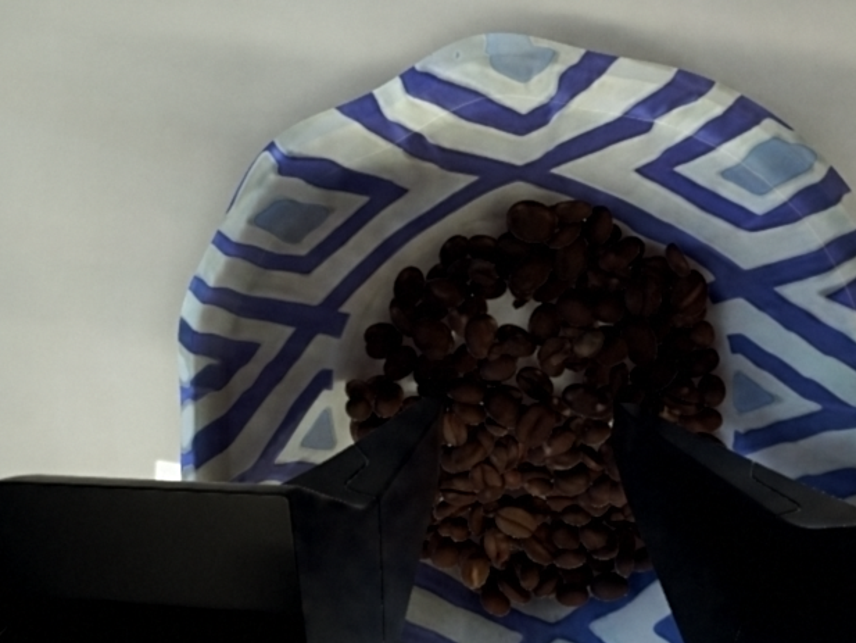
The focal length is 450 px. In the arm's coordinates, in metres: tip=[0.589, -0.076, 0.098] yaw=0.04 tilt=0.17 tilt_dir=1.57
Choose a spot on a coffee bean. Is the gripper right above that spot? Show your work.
Coffee bean: at (529, 382)
Where the gripper would land: (525, 414)
Gap right in the image ≈ 0.001 m
Gap up in the image ≈ 0.008 m
Image right, in the arm's axes = (cos(yaw), sin(yaw)) = (cos(0.04), sin(0.04)) = (0.999, 0.040)
Image up, in the arm's axes = (-sin(yaw), cos(yaw)) = (-0.040, 0.999)
Move = gap right · image right + gap up · image up = 0.001 · (0.999, 0.040) + 0.008 · (-0.040, 0.999) = (0.001, 0.008) m
Goal = tip + move = (0.589, -0.076) + (0.001, 0.008) = (0.590, -0.068) m
Length of the move = √(0.001² + 0.008²) = 0.008 m
Lined up (within 0.02 m)? 0.008 < 0.02, so yes
